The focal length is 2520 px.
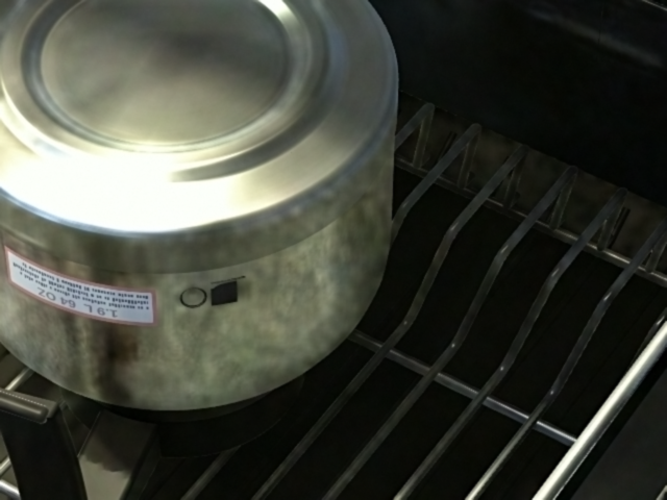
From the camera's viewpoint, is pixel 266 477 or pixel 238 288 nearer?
pixel 238 288

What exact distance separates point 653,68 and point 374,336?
169 millimetres

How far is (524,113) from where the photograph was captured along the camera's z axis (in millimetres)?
1090

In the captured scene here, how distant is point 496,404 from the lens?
0.997m

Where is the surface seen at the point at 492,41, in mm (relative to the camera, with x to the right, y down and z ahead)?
(68, -89, 1073)

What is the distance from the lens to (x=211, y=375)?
35.11 inches

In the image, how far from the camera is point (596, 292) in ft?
3.631

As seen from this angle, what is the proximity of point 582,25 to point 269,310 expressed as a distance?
0.232m

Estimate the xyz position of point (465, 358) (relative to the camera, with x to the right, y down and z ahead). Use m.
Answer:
(0.056, 0.047, 1.079)

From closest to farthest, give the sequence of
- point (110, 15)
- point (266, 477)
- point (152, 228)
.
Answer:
point (152, 228) → point (110, 15) → point (266, 477)

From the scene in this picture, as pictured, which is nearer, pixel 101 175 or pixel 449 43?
pixel 101 175

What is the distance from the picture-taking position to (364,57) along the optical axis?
895mm

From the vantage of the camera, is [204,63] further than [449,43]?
No

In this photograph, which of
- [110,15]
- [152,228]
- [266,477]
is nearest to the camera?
[152,228]

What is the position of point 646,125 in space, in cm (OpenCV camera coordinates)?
(13.1, -5.2, 105.3)

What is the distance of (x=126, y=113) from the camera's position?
0.871 m

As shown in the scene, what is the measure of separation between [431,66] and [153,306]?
281 millimetres

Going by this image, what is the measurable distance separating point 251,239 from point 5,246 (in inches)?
3.49

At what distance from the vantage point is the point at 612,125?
106.4cm

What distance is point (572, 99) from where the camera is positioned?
1068 millimetres

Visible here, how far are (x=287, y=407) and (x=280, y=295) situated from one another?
120mm

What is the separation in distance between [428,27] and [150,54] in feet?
0.744

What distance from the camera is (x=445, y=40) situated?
108.9 centimetres
